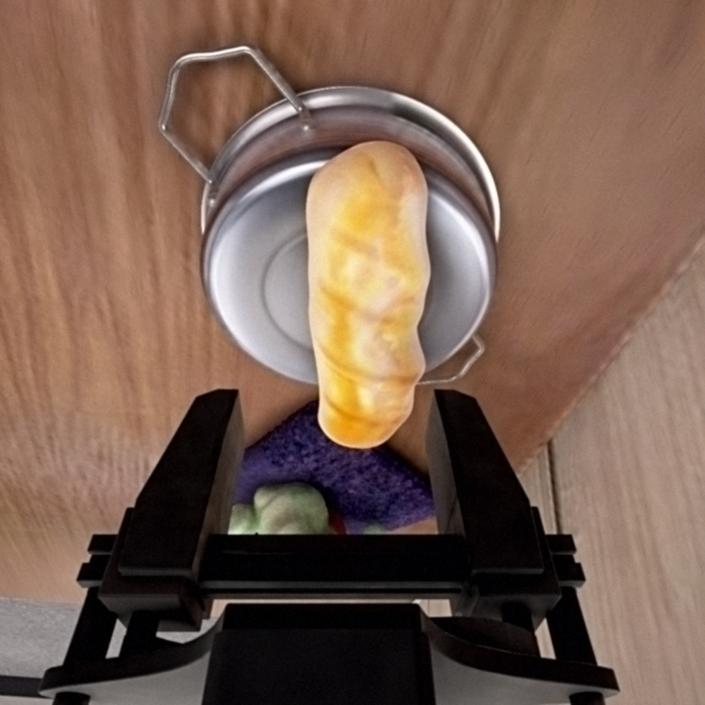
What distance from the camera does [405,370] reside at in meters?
0.143

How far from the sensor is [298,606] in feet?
0.233

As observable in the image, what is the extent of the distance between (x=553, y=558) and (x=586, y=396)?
14.6 cm

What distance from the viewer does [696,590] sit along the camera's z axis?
16.3 centimetres

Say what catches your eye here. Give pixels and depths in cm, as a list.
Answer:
- yellow toy bread [358,248]: 11.4 cm

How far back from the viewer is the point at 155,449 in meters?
0.269

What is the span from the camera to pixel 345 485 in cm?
26.1

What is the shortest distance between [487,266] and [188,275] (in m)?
0.107

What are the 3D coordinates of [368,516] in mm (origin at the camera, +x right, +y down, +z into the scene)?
(9, 87, 281)

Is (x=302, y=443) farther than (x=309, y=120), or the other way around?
(x=302, y=443)

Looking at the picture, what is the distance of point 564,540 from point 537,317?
11.2cm

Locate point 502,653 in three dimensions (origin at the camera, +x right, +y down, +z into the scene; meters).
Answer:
(0.024, 0.049, 0.086)

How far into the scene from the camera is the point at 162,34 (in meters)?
0.138

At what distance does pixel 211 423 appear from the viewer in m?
0.122

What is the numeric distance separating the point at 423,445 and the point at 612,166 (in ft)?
0.498

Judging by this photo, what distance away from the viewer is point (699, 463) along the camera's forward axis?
6.70 inches

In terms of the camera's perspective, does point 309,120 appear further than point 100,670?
Yes

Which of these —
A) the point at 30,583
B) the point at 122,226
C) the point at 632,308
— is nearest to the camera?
the point at 122,226
